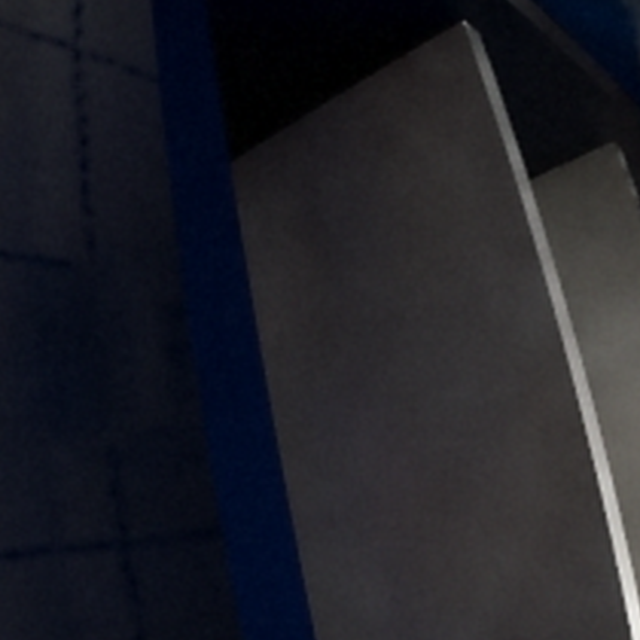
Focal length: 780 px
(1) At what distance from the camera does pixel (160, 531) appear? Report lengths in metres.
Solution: 0.142
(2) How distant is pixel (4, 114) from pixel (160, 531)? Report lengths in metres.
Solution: 0.130
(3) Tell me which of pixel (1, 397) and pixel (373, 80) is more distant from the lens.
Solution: pixel (373, 80)
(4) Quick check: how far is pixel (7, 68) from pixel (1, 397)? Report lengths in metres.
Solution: 0.096
